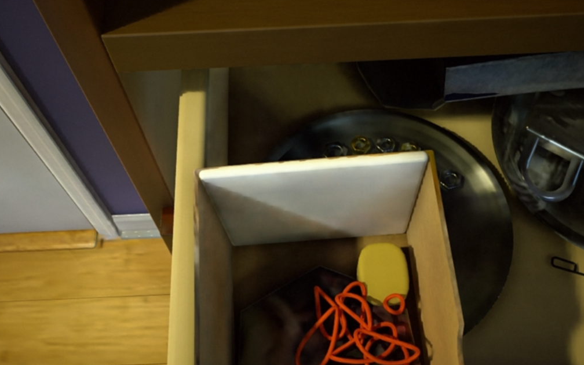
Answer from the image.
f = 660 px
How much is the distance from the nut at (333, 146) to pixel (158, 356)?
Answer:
The Euclidean distance from the nut at (333, 146) to pixel (158, 356) measures 41.3 inches.
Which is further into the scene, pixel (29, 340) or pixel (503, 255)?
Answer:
Of pixel (29, 340) and pixel (503, 255), the one farther from the camera is pixel (29, 340).
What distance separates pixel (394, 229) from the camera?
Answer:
From the viewpoint of this photo, pixel (394, 229) is 11.3 inches away.
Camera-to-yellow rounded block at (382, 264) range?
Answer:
Looking through the camera, the yellow rounded block at (382, 264) is about 10.6 inches away.
